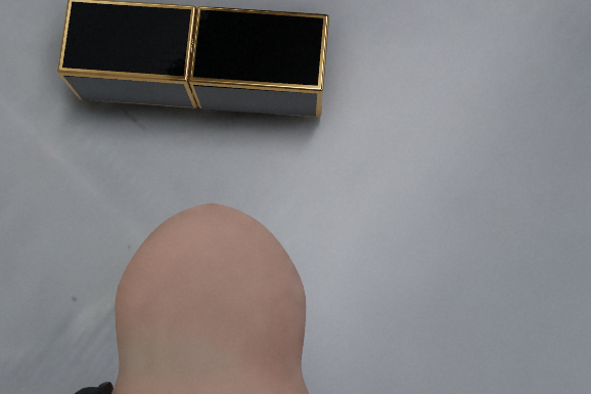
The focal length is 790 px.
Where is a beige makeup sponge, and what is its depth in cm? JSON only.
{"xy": [185, 345], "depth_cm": 12.5}
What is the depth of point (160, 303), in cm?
12.6
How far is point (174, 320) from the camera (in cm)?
12.5
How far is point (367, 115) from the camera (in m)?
0.236
